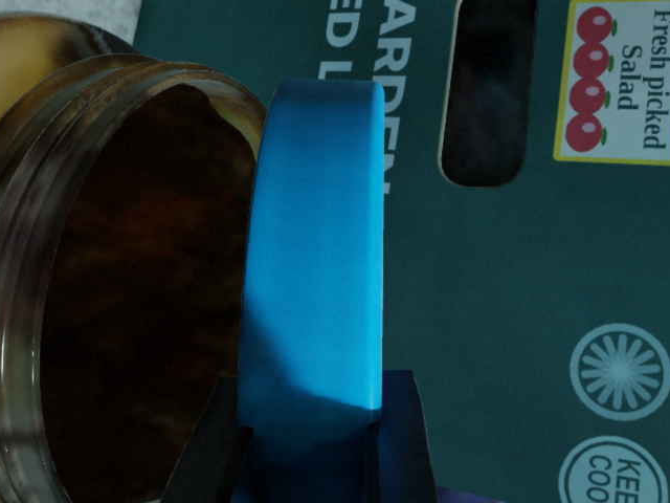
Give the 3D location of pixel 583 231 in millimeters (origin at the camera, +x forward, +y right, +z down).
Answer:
(284, 101, -8)

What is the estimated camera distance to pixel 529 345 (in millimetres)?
281

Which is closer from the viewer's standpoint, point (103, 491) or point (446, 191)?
point (103, 491)

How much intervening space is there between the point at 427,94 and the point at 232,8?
0.387 ft

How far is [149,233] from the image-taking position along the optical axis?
181 mm

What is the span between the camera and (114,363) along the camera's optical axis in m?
0.18

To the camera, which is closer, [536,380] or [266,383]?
[266,383]

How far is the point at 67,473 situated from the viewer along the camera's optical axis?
14.5 centimetres

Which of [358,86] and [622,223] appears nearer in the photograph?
[358,86]

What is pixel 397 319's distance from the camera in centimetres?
30.2

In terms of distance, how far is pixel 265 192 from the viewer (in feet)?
0.28

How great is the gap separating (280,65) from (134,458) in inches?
9.48

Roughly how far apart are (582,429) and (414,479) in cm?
22.4

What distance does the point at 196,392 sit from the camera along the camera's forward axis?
0.17m

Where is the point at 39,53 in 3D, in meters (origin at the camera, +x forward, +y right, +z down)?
(0.118, -0.049, -0.032)

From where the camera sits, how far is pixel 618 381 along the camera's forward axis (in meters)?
0.27

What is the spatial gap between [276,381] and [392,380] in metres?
0.02
